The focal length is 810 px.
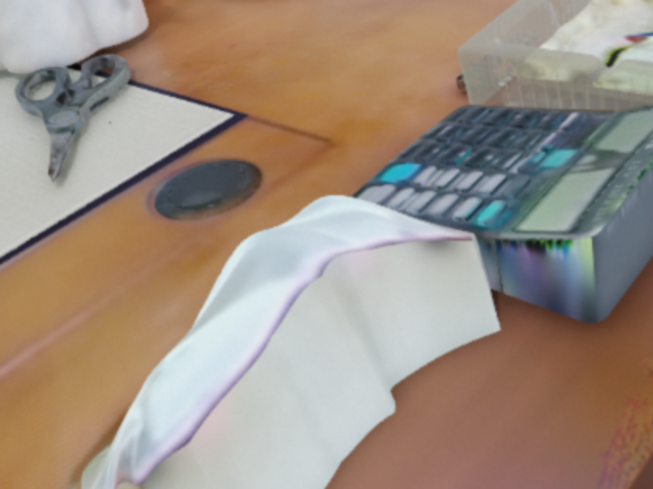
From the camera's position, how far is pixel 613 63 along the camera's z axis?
464mm

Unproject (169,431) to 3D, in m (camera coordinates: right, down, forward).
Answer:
(-0.049, 0.060, 0.266)

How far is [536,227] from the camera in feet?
1.058

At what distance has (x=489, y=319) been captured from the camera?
1.072 feet

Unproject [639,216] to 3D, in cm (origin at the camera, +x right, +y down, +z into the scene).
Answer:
(12.9, -1.2, 32.0)

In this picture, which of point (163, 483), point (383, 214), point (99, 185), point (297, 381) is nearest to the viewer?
point (163, 483)

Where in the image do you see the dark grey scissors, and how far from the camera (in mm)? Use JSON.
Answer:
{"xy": [61, 117], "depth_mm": 566}

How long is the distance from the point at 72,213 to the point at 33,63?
22.7 cm

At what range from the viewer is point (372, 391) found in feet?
0.995

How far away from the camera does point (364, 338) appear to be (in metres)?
0.306

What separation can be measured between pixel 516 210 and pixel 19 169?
13.54 inches

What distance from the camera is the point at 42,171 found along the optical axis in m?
0.534

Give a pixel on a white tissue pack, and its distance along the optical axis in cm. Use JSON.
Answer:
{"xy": [222, 428], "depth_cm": 26.6}

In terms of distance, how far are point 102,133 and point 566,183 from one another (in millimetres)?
339

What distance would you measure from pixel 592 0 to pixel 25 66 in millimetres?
434

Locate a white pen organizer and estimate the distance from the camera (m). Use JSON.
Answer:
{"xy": [61, 0], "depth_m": 0.641}

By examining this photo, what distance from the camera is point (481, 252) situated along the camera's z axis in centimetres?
34.0

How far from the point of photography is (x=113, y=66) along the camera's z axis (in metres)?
0.649

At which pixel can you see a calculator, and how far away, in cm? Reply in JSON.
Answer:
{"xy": [558, 210], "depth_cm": 32.5}

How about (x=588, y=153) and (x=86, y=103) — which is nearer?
(x=588, y=153)

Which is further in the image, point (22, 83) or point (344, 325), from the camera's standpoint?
point (22, 83)
